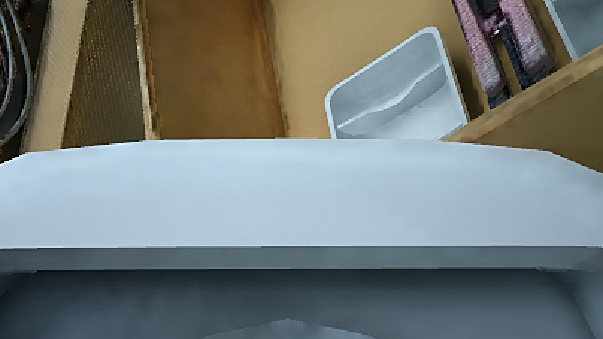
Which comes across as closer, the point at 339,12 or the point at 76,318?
the point at 76,318

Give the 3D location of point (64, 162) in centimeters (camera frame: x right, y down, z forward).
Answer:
(-1.3, 0.0, 6.3)

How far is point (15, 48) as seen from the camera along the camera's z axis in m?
0.412

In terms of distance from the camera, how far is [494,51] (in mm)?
336

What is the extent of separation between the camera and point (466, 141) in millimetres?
239

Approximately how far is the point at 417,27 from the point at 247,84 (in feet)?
0.198

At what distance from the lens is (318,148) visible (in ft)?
0.210

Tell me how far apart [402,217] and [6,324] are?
0.089ft

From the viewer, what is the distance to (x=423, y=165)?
62 millimetres

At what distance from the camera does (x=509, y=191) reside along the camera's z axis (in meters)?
0.060

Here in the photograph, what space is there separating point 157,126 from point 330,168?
25.8 centimetres

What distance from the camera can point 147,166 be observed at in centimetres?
6.2

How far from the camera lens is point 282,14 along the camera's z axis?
1.388ft

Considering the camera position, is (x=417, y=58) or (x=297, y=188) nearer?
(x=297, y=188)

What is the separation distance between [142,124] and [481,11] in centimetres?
13.6

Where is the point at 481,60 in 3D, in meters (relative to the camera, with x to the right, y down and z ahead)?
(0.053, -0.032, 0.333)

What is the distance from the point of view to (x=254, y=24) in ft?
1.367

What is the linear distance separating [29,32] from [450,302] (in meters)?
0.373

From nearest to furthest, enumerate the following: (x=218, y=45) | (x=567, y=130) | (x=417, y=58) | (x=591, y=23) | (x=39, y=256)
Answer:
(x=39, y=256)
(x=567, y=130)
(x=591, y=23)
(x=417, y=58)
(x=218, y=45)

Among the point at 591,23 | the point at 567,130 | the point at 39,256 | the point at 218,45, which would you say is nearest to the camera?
the point at 39,256

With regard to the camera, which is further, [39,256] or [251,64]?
[251,64]

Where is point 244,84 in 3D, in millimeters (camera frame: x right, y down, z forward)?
(-19, -29, 382)

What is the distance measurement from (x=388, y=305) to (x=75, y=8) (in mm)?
367
